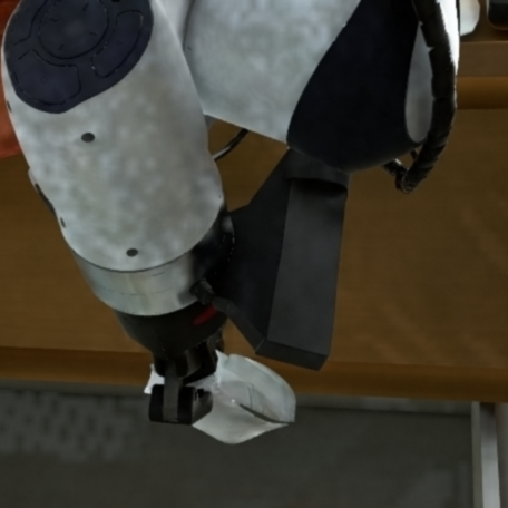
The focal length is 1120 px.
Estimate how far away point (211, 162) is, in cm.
57.2
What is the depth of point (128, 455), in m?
1.087
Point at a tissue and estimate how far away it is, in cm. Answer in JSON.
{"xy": [271, 398], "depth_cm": 76.1}
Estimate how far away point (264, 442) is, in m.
1.083
